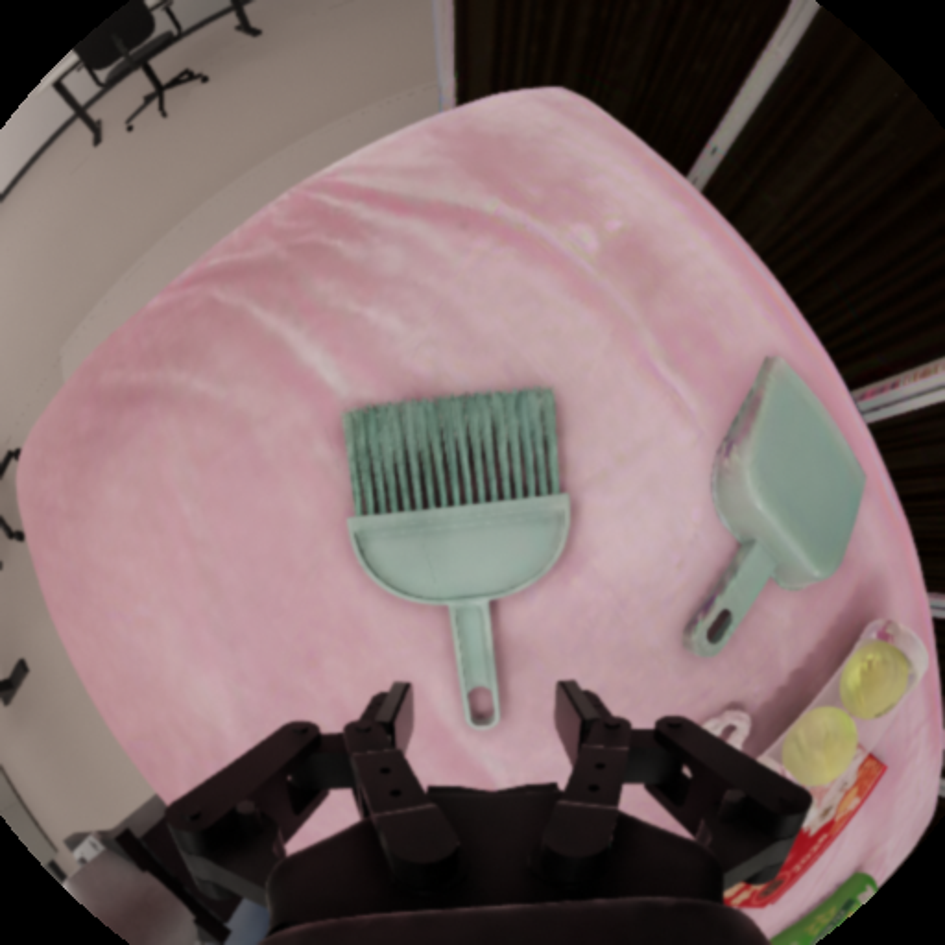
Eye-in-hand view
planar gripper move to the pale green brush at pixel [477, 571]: left: 0.2 centimeters; up: 4.6 centimeters
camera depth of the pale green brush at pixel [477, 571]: 21.3 centimeters
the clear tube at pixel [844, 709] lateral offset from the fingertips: right: 25.7 centimeters
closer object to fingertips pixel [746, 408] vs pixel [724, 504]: pixel [724, 504]
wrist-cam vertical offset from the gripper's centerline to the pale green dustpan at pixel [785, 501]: up: 8.0 centimeters
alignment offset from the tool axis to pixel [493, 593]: right: 0.7 centimeters; up: 3.4 centimeters
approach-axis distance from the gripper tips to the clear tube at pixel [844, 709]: 2.8 centimeters
